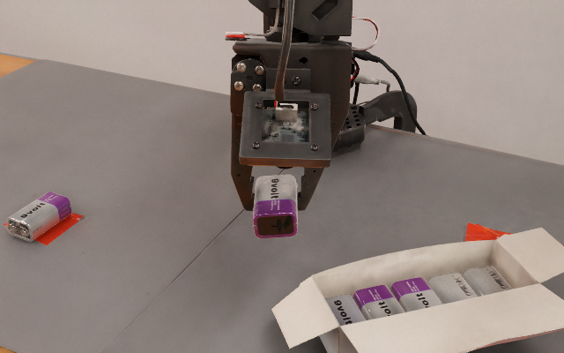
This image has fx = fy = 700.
camera depth of the black cable at pixel (411, 110): 26.7 inches.
camera depth of the surface at (234, 198): 23.4 inches.
camera depth of the surface at (448, 153): 26.0 inches.
